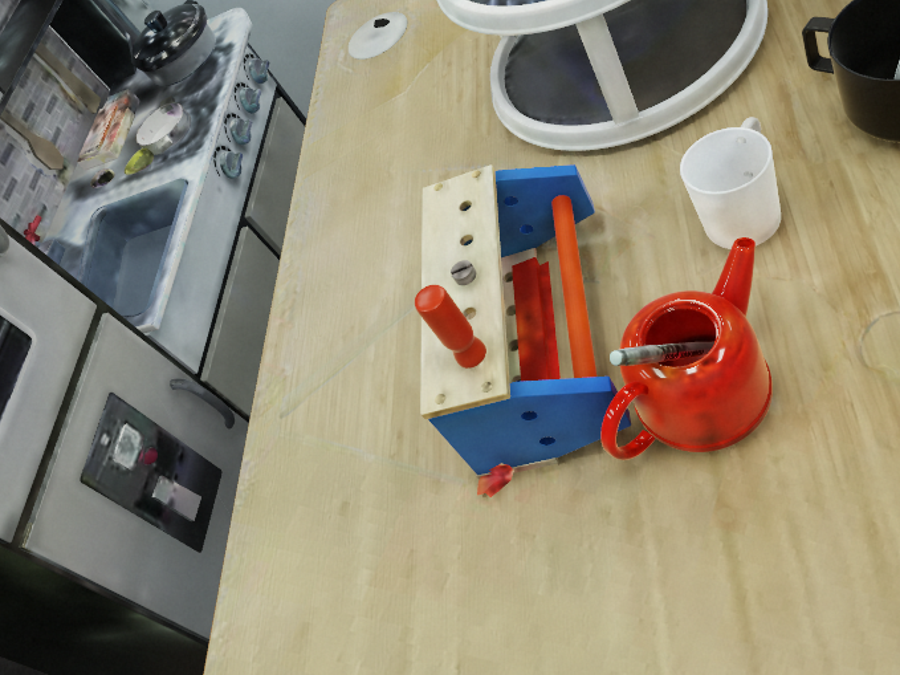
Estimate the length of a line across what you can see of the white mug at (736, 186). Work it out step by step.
True span ~ 10.3 cm
Opposite edges: (713, 132), (760, 242)
Apparent span = sqrt((760 - 713)**2 + (242 - 132)**2) = 120 px
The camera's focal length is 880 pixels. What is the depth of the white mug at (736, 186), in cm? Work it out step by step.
Distance from the camera = focal length * true span / apparent span = 880 * 10.3 / 120 = 75.5 cm
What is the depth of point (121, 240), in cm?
130.2
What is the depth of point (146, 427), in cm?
101.4
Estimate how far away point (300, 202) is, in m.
1.10
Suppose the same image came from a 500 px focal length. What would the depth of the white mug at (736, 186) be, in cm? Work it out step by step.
Distance from the camera = focal length * true span / apparent span = 500 * 10.3 / 120 = 42.9 cm
